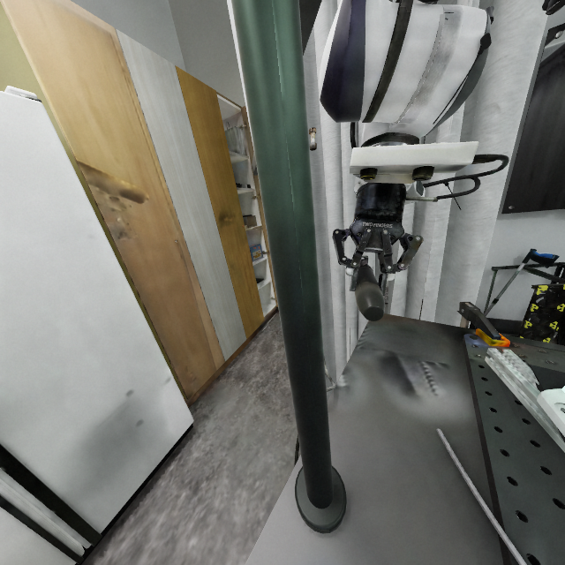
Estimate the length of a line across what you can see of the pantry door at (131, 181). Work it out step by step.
Real size ≈ 38.7 cm
Opposite edges: (93, 200), (160, 168)
Apparent size = √((160 − 93)² + (200 − 168)²) = 74 px
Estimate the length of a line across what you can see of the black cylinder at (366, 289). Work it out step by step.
Real size ≈ 3.9 cm
Opposite edges: (355, 294), (378, 285)
Apparent size = √((378 − 355)² + (294 − 285)²) = 25 px
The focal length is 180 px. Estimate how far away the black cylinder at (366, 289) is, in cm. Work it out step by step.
Distance from the camera = focal length × real size ÷ apparent size = 180 × 3.9 ÷ 25 = 28.1 cm
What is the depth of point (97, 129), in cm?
82.4
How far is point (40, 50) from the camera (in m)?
0.681
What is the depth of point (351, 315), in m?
0.682
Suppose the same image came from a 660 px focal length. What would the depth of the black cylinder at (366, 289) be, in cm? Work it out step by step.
Distance from the camera = focal length × real size ÷ apparent size = 660 × 3.9 ÷ 25 = 103.0 cm
